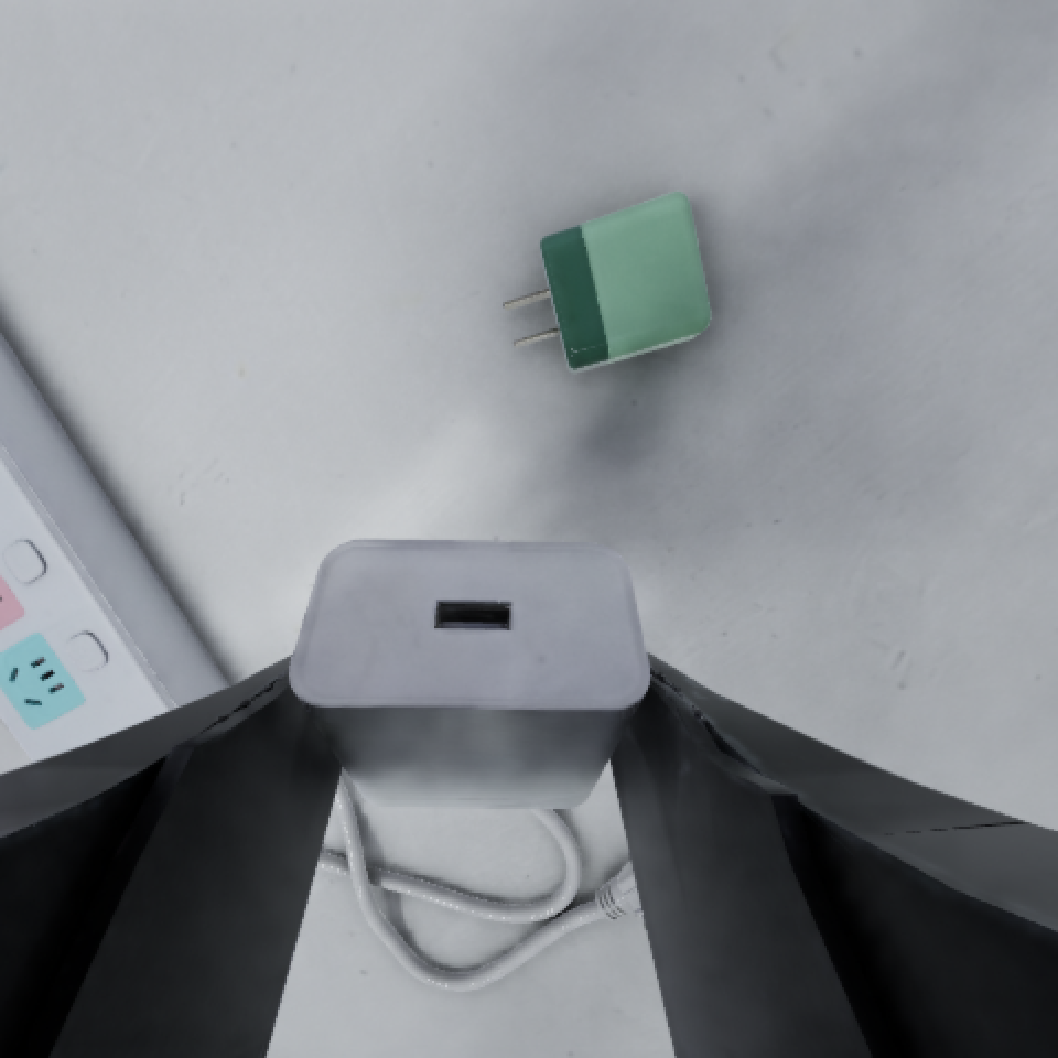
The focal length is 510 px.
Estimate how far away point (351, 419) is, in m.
0.203
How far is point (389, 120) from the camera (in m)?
0.179
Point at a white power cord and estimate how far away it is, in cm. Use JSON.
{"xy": [624, 895], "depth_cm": 21.4}
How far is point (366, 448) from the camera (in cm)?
20.5
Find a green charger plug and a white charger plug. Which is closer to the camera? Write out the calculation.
Green charger plug: at (646, 258), depth ≈ 15.3 cm
White charger plug: at (455, 657), depth ≈ 7.9 cm
Comparison: 7.9 < 15.3
Answer: white charger plug
